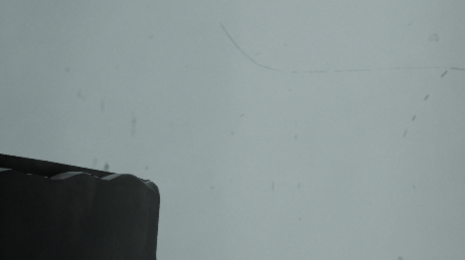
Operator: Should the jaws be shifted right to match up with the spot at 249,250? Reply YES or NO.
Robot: NO
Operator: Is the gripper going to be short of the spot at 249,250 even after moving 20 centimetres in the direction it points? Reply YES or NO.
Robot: NO
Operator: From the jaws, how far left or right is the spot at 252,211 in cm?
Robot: left: 4.3 centimetres
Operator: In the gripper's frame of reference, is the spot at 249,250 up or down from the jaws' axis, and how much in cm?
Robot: down: 19.2 centimetres
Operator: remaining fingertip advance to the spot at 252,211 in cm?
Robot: 18.8 centimetres
